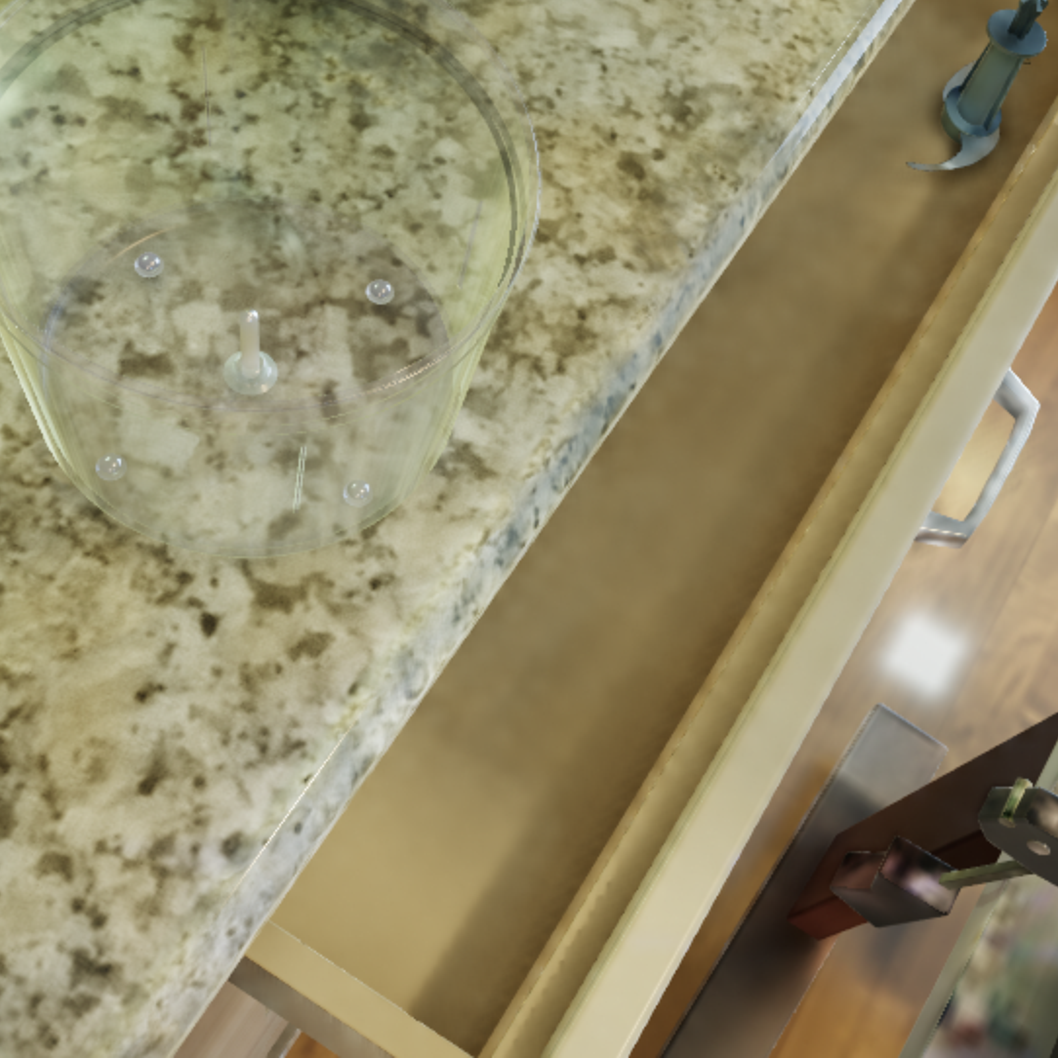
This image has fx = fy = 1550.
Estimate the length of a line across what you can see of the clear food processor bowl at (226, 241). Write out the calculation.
Physical size ≈ 13.5 cm
Edges: (6, 346), (524, 100)
Apparent size = sqrt((524 - 6)^2 + (346 - 100)^2) = 573 px
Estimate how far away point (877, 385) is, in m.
0.651
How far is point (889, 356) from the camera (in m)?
0.659
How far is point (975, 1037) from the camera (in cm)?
46.7
